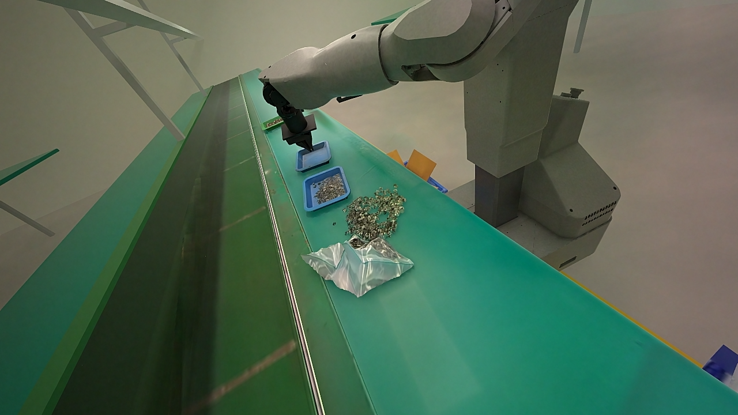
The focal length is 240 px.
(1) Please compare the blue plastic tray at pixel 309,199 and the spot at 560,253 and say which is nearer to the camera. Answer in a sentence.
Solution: Between the blue plastic tray at pixel 309,199 and the spot at 560,253, the one more in the foreground is the blue plastic tray at pixel 309,199.
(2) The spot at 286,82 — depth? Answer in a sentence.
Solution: The photo places the spot at 286,82 at a depth of 50.0 centimeters.
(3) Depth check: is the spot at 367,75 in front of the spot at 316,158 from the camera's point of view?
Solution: yes
